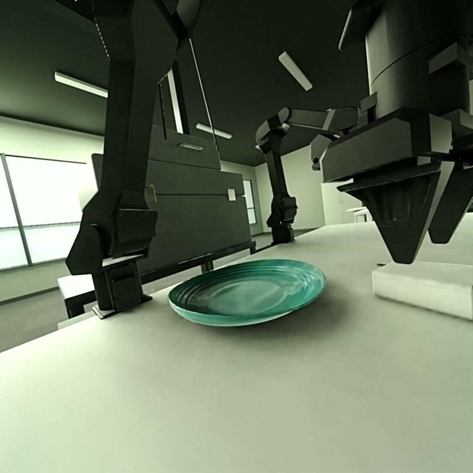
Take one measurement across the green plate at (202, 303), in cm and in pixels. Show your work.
Real size: about 16.0 cm
Edge pixels: (174, 309), (324, 276)
Apparent size = sqrt((324 - 174)^2 + (309 - 276)^2) = 154 px
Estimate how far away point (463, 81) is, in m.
0.124
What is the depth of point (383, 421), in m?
0.078
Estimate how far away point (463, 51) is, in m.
0.122
